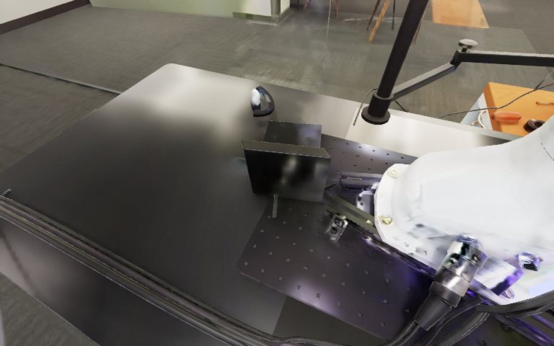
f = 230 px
Measured from the camera, the closer of the handheld controller at (254,96) and the black rectangular slab at (303,171) is the black rectangular slab.
The estimated depth of the spot at (234,296) from the camera is 0.29 metres.
Straight-line distance, the black rectangular slab at (303,171) to the handheld controller at (254,96): 0.27 metres.
The camera is separated from the spot at (275,213) by 0.34 metres.
Measured from the camera, the spot at (221,258) is 0.33 metres away.
The camera depth at the spot at (524,246) is 0.21 metres.
